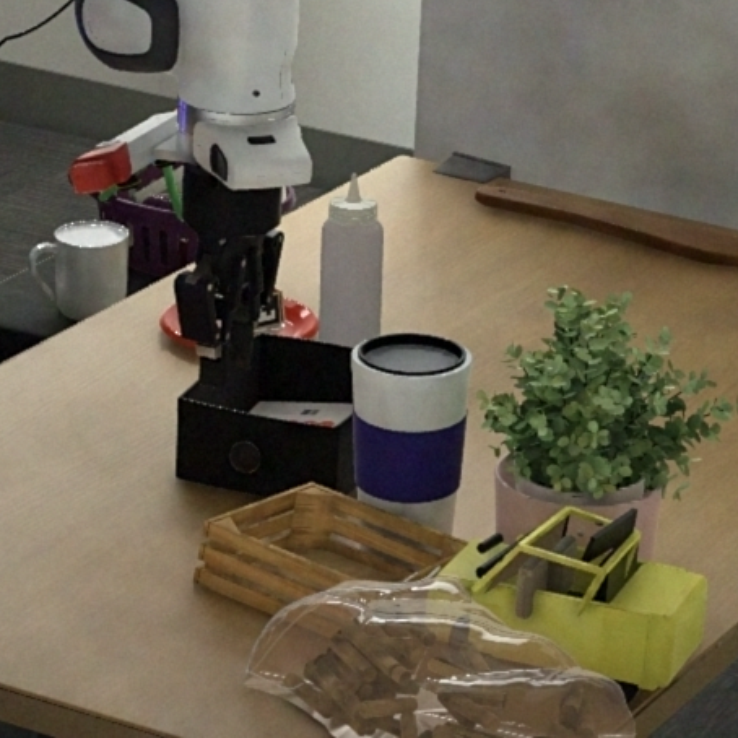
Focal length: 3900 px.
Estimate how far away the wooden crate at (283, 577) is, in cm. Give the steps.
Real span ≈ 16.4 cm
Edges: (193, 572), (412, 520)
Apparent span = √((412 - 193)² + (572 - 520)²) = 225 px
Distance = focal length · real span / apparent span = 3900 · 16.4 / 225 = 284.3 cm
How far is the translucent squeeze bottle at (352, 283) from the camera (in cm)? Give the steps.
Real span ≈ 5.0 cm
Edges: (320, 282), (381, 284)
Apparent span = √((381 - 320)² + (284 - 282)²) = 61 px
Distance = focal length · real span / apparent span = 3900 · 5.0 / 61 = 319.7 cm
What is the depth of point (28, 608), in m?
2.800
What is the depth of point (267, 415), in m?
3.120
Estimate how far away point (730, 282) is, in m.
3.527
